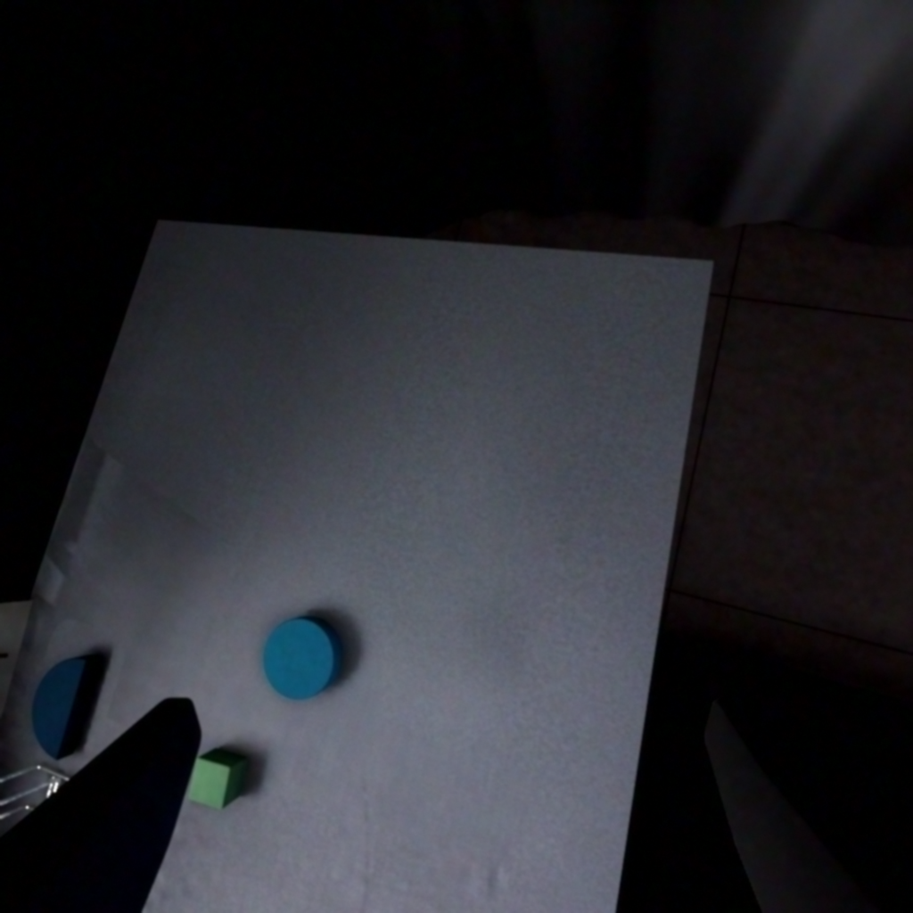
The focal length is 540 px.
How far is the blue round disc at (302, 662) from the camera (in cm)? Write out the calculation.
Real size ≈ 5.4 cm
Opposite edges: (302, 616), (302, 699)
Size in the image = 699 − 616 = 83 px
Depth = focal length × real size / size in the image = 540 × 5.4 / 83 = 35.1 cm
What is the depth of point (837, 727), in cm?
73.5
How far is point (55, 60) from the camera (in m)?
0.62
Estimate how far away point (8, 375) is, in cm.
71.4
